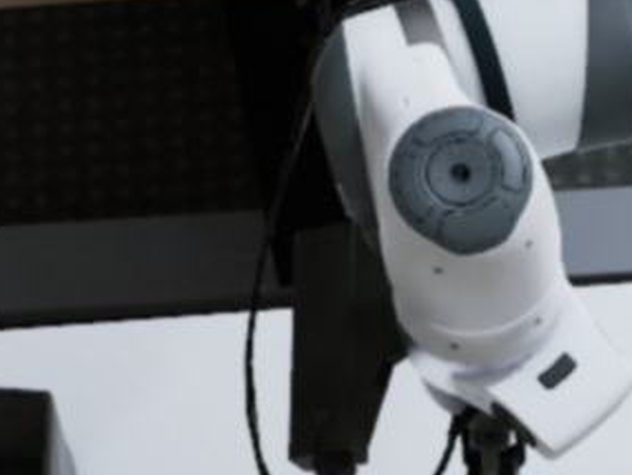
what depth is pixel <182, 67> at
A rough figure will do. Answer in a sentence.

I'd estimate 3.1 m.

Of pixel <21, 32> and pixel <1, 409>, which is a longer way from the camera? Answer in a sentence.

It would be pixel <21, 32>.

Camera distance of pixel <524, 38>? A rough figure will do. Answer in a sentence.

I'd estimate 1.5 m.

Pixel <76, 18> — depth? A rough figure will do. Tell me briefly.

3.1 m, roughly.

